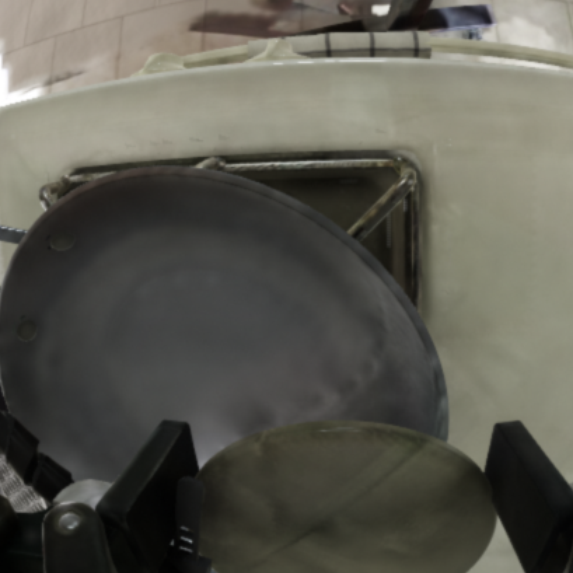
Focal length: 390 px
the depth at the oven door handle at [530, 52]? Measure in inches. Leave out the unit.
10.3
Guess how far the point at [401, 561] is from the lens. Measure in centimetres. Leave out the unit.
8.9
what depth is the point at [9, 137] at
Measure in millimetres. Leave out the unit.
206
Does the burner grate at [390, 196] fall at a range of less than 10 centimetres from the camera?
no
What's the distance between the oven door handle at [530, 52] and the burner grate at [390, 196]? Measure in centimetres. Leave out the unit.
26.8
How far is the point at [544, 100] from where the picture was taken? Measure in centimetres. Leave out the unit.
15.9
